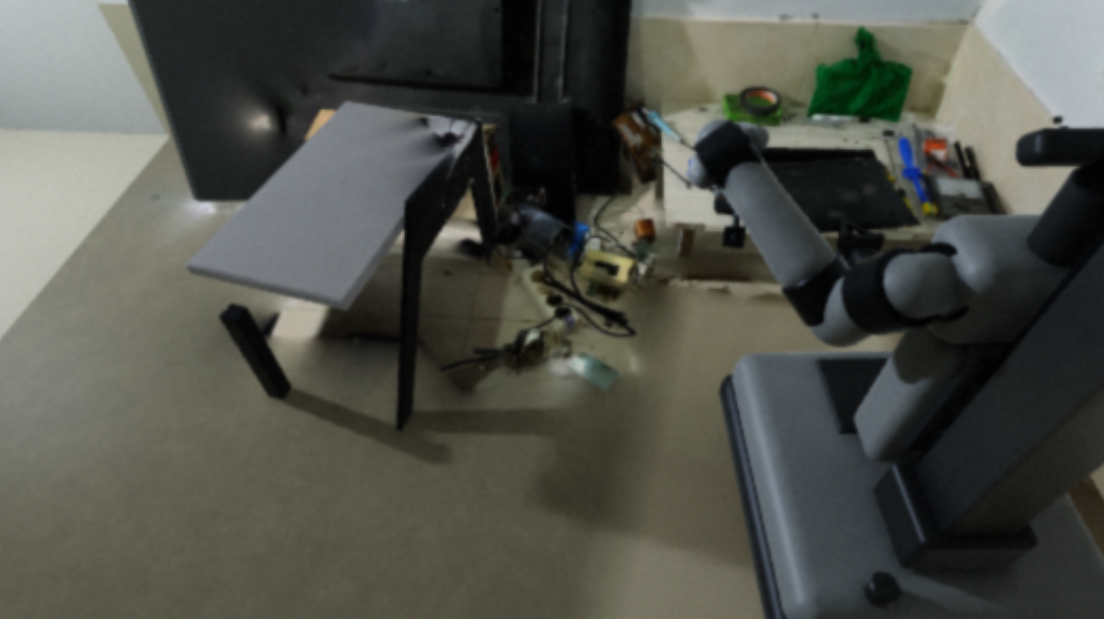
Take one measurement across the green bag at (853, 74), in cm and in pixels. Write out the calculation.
Real size: about 24.0 cm
Edge pixels: (815, 67), (907, 86)
Size in the image = sqrt((907 - 815)^2 + (86 - 67)^2) = 94 px
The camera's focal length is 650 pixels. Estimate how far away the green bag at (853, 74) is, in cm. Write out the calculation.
Distance from the camera = focal length * real size / size in the image = 650 * 24.0 / 94 = 166.0 cm
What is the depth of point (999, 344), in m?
0.788
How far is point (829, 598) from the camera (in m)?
0.882
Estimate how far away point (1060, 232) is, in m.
0.676
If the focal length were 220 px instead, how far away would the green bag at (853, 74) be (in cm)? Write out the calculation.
Distance from the camera = focal length * real size / size in the image = 220 * 24.0 / 94 = 56.2 cm
